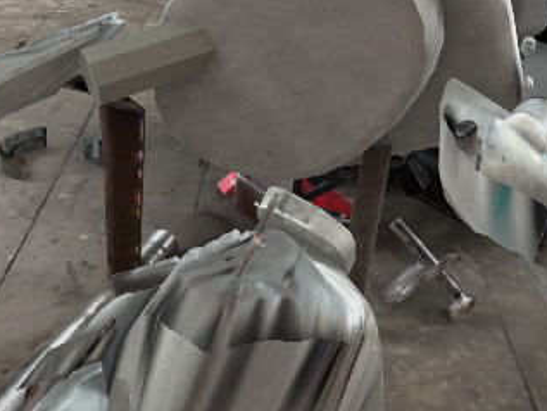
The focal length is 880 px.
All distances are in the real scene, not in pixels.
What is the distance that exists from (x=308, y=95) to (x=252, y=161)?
0.07 meters

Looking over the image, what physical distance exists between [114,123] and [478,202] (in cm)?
41.3

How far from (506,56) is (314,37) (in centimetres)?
13.8

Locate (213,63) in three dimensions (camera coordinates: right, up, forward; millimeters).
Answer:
(-42, 100, 627)

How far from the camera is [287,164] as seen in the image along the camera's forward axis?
2.107ft

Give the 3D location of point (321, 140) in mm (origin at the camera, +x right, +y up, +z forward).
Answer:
(34, 46, 626)

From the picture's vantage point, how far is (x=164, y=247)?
953 mm

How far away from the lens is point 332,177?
3.194 feet

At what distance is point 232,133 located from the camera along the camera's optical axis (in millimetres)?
646

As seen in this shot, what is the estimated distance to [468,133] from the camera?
52.8 cm

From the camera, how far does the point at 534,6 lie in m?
1.14

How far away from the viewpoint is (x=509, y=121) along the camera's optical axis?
0.56 metres

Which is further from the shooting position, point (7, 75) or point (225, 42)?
point (225, 42)

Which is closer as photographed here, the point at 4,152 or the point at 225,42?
the point at 225,42

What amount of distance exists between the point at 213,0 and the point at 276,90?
7.4cm

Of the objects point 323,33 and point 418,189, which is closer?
point 323,33

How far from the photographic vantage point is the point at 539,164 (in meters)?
0.54
